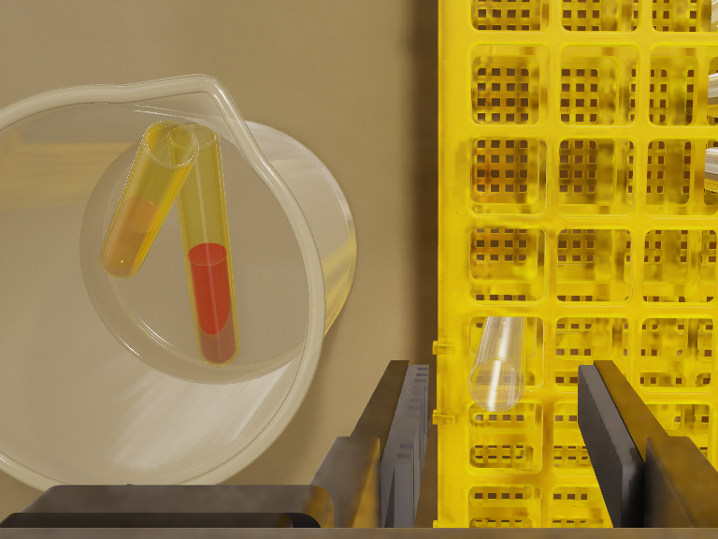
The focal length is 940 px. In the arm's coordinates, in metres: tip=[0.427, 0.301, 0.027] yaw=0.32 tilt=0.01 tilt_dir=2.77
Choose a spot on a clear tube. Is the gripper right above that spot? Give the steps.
Clear tube: pixel (491, 390)
Going straight down, the gripper lands at: (495, 321)
Offset right in the picture ≈ -0.001 m
Offset up in the picture ≈ -0.010 m
Picture right, in the arm's axes = (cos(yaw), sin(yaw)) = (cos(0.32), sin(0.32)) = (0.949, 0.315)
Picture up, in the arm's axes = (-sin(yaw), cos(yaw)) = (-0.315, 0.949)
Move = offset right × picture right + offset up × picture up = -0.001 × (0.949, 0.315) + (-0.010) × (-0.315, 0.949) = (0.002, -0.010) m
Goal = tip + move = (0.427, 0.301) + (0.002, -0.010) = (0.429, 0.291) m
Length of the move = √(0.002² + (-0.010)²) = 0.010 m
Lined up (within 0.02 m)? 0.010 < 0.02, so yes
